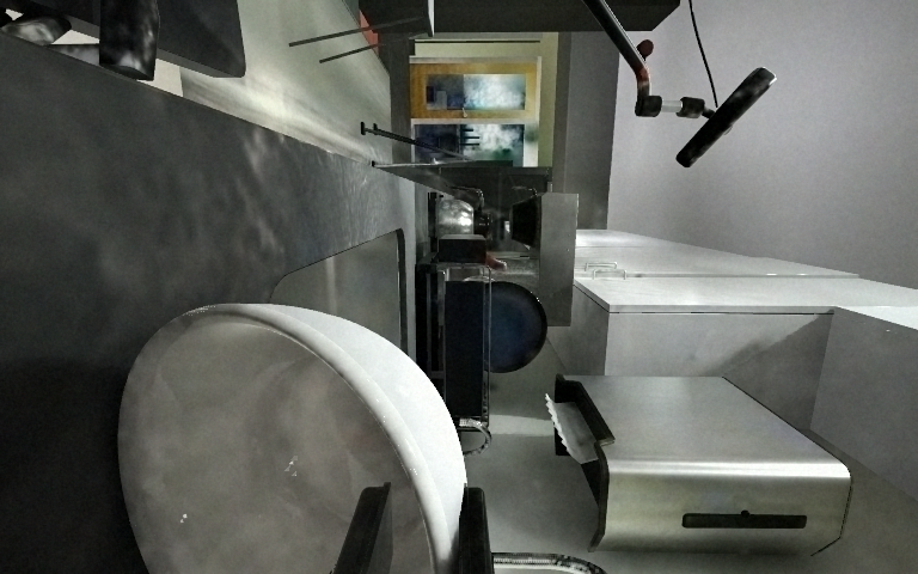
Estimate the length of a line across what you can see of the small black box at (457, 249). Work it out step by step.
Real span ≈ 10.3 cm
Opposite edges: (438, 249), (486, 249)
Span in the image = 486 - 438 = 48 px
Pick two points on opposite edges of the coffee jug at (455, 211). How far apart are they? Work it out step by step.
Real span ≈ 14.5 cm
Opposite edges: (438, 211), (481, 211)
Span in the image = 481 - 438 = 43 px
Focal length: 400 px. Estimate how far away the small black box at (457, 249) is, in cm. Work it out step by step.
Depth = focal length × real span / span in the image = 400 × 10.3 / 48 = 85.8 cm
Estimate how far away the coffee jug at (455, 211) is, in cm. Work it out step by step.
Depth = focal length × real span / span in the image = 400 × 14.5 / 43 = 134.9 cm
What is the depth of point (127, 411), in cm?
12.6
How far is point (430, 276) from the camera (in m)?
1.21
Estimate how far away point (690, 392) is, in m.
0.82
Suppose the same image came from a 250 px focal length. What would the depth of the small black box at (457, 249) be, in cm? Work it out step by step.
Depth = focal length × real span / span in the image = 250 × 10.3 / 48 = 53.6 cm
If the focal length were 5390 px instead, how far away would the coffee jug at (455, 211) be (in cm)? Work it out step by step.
Depth = focal length × real span / span in the image = 5390 × 14.5 / 43 = 1817.6 cm
